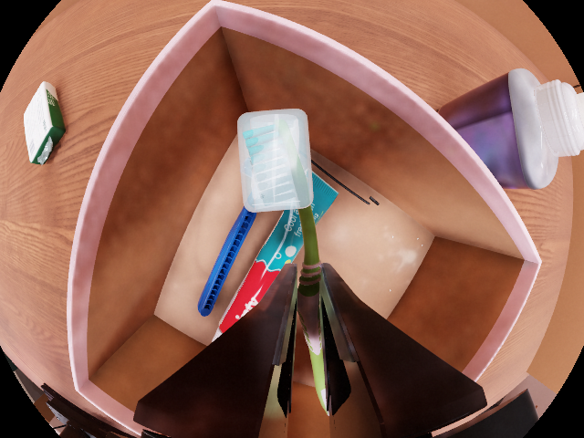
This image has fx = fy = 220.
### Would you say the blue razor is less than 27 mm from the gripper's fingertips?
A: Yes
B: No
B

